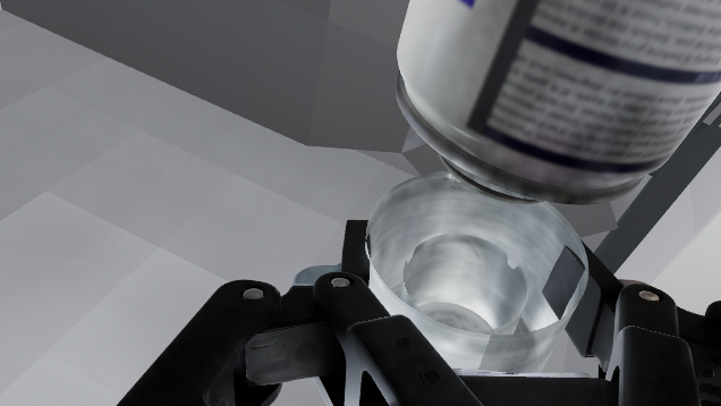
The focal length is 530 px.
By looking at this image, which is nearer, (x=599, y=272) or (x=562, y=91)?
(x=562, y=91)

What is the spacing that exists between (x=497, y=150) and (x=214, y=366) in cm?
6.1

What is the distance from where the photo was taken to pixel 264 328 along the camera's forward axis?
0.358ft

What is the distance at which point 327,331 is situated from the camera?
117mm

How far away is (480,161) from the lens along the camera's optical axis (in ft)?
0.311

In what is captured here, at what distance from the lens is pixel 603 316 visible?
12.8cm

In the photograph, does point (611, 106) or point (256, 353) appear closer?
point (611, 106)

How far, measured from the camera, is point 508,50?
0.080m

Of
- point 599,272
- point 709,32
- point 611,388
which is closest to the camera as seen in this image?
point 709,32

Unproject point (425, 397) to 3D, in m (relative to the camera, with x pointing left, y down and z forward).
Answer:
(-0.010, 0.030, 0.081)

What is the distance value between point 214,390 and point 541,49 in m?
0.076

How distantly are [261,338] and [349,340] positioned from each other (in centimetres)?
2.3

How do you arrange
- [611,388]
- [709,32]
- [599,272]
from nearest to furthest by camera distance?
[709,32] → [611,388] → [599,272]

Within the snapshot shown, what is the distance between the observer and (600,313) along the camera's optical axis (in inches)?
5.09

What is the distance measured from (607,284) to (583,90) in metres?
0.069

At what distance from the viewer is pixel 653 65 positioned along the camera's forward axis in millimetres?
75

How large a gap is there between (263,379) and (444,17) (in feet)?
0.272

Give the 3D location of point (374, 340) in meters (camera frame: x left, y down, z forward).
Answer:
(-0.003, 0.024, 0.093)

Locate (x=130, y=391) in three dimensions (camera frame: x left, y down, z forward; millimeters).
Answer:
(37, 30, 85)

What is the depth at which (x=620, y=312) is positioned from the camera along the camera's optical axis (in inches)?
4.46

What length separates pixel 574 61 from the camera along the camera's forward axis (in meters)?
0.076

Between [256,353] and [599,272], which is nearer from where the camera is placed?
[256,353]
